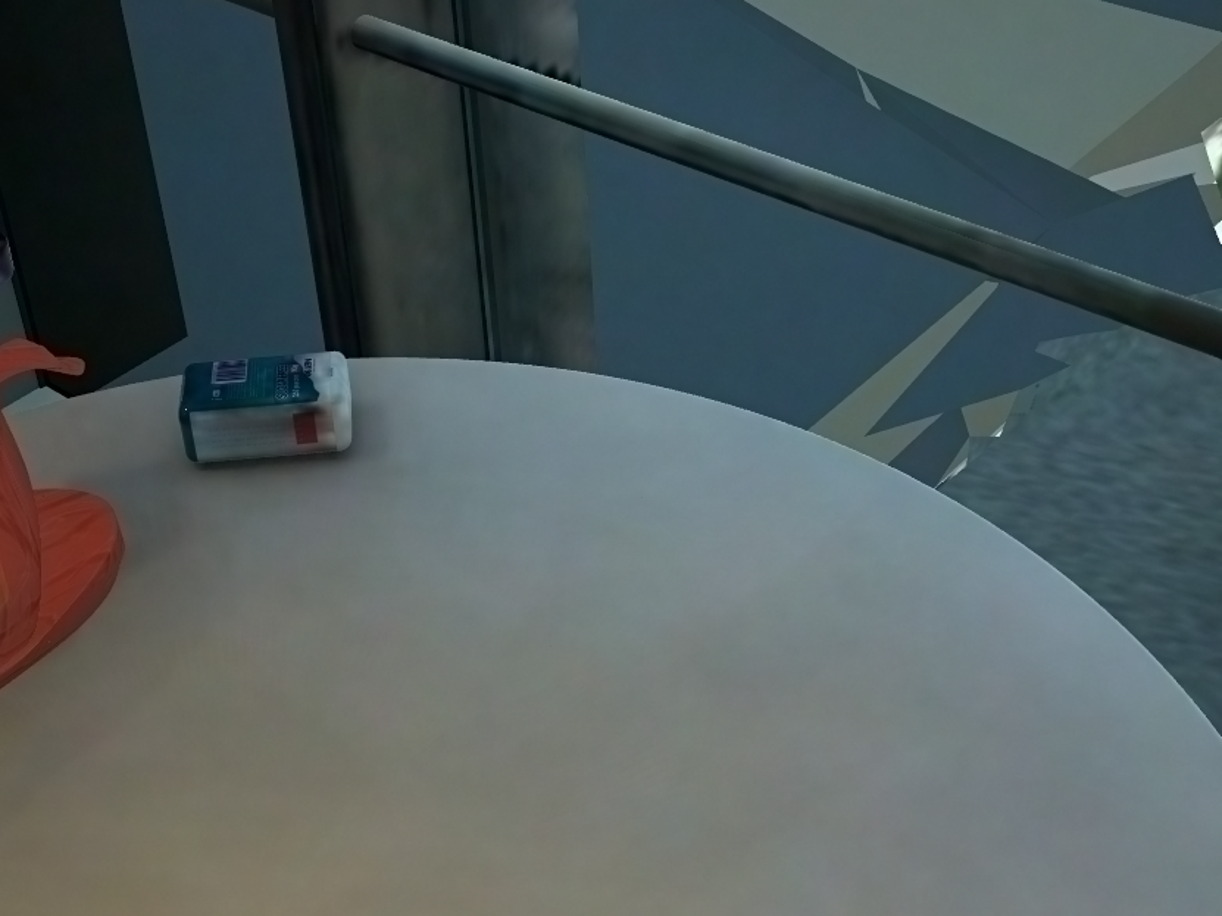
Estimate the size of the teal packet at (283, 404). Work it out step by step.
Real size ≈ 9.7 cm
Edge pixels: (178, 414), (351, 399)
Size in pixels = √((351 - 178)² + (414 - 399)²) = 174 px
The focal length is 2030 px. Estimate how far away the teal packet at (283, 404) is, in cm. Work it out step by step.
Depth = focal length × real size / size in pixels = 2030 × 9.7 / 174 = 113.2 cm
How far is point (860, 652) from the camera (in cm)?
100.2
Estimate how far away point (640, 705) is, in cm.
98.3
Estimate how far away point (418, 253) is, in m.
2.11
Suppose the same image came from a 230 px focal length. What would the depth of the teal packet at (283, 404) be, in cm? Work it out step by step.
Depth = focal length × real size / size in pixels = 230 × 9.7 / 174 = 12.8 cm
